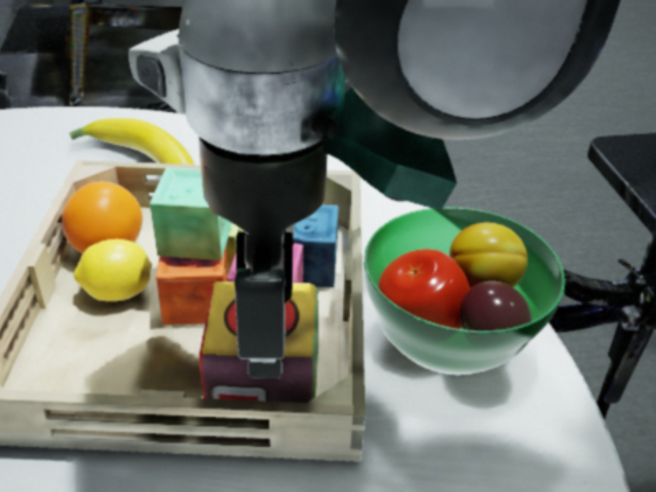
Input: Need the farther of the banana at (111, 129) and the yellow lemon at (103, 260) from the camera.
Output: The banana
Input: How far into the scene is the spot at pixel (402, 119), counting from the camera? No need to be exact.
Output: ~0.29 metres
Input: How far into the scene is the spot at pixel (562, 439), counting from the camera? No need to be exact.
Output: ~0.54 metres
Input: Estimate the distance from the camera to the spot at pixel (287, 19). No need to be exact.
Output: ~0.34 metres
